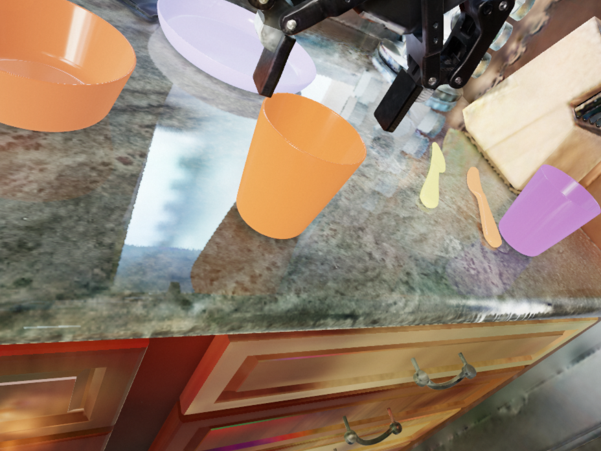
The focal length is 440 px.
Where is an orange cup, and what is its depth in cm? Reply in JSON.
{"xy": [283, 144], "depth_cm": 26.5}
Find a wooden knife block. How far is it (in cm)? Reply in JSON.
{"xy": [585, 66], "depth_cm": 56.3}
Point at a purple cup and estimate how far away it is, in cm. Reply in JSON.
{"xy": [543, 224], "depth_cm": 46.8}
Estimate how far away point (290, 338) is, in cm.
36.0
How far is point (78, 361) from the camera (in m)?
0.283
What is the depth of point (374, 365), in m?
0.477
